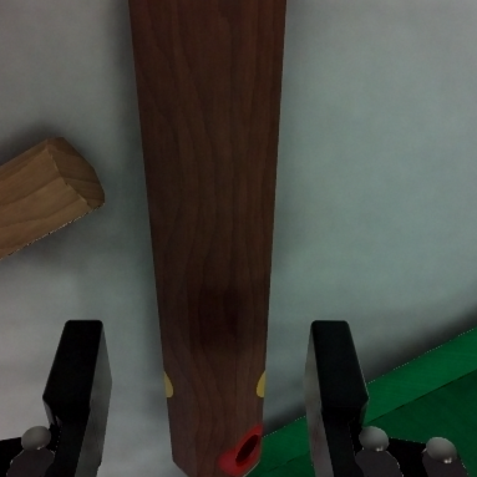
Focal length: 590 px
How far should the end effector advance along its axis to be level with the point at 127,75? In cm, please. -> 3.3 cm more.
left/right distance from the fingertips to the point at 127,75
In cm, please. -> Close to 1.6 cm left.
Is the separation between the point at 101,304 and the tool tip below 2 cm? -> Nope.
